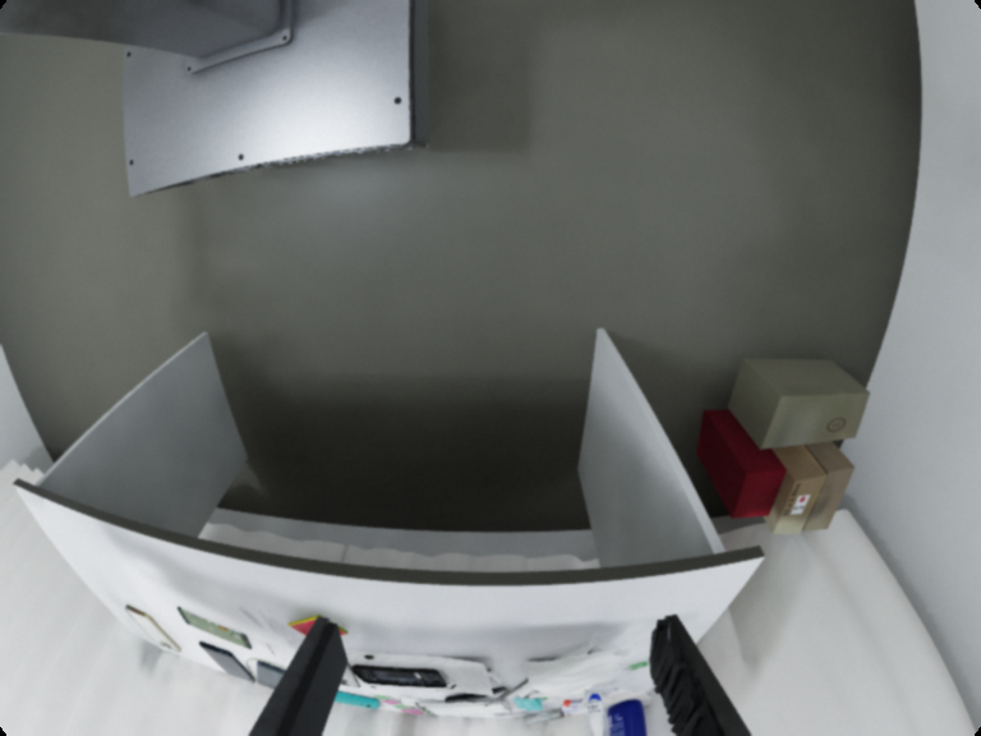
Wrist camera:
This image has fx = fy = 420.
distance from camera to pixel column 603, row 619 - 0.42 metres.
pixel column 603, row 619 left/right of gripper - Right.
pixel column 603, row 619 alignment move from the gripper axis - 0.13 metres right / 0.26 metres down.
